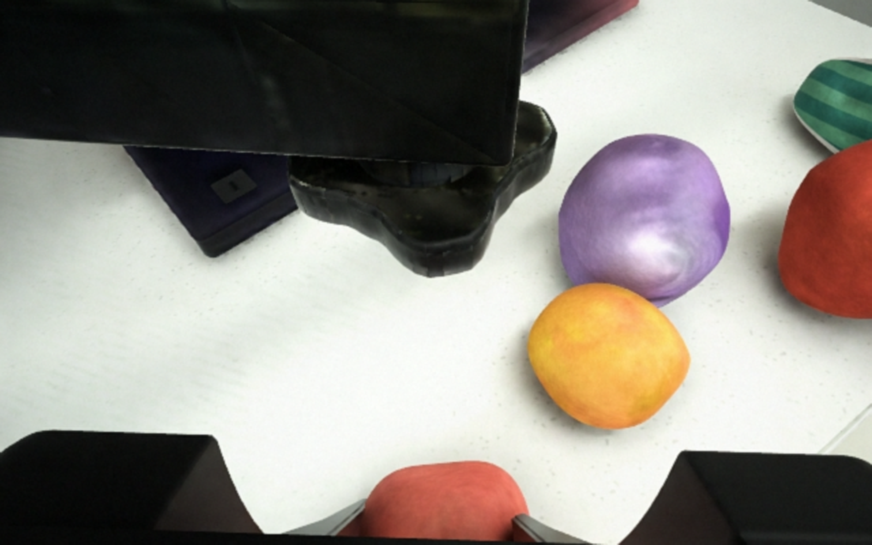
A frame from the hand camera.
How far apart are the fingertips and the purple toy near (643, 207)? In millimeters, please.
125
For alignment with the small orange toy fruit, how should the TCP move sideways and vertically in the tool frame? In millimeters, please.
52 right; 36 up
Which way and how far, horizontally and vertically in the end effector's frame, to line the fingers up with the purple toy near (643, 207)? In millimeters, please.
75 right; 74 up
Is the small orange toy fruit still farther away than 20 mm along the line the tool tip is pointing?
yes
